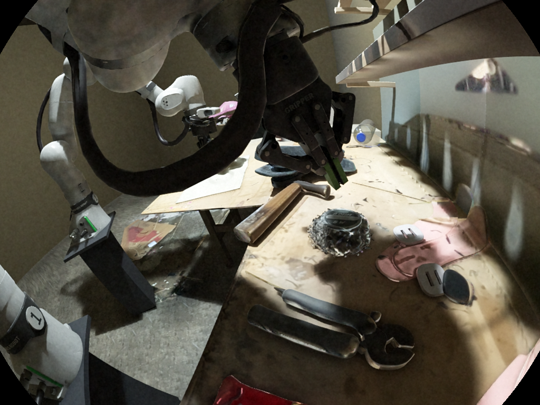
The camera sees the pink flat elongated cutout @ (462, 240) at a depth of 21.3 cm.
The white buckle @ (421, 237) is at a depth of 23.5 cm.
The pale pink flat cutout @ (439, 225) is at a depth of 25.5 cm.
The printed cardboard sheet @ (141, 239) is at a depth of 139.7 cm.
